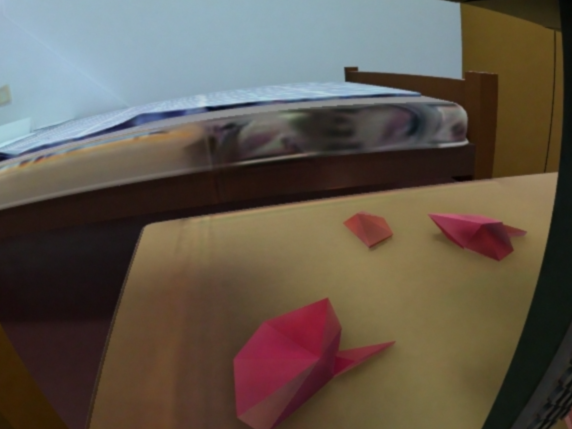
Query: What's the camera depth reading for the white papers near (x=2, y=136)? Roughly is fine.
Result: 115 cm.
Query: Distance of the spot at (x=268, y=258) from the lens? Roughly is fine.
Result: 15 cm.
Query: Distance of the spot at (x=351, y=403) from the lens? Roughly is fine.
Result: 8 cm.
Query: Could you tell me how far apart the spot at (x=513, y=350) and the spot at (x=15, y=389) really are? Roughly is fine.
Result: 14 cm.
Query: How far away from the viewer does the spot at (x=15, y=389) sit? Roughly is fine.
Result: 7 cm.
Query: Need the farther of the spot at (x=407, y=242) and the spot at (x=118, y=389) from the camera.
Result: The spot at (x=407, y=242).
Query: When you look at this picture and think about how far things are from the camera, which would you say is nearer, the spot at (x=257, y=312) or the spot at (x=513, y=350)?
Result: The spot at (x=513, y=350).
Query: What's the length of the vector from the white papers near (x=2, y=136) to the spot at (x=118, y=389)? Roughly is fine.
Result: 162 cm.
